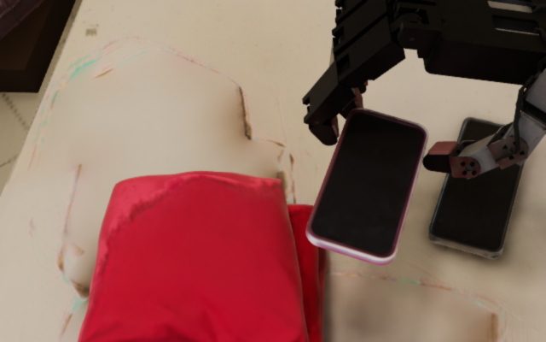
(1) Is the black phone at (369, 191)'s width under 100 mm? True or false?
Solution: True.
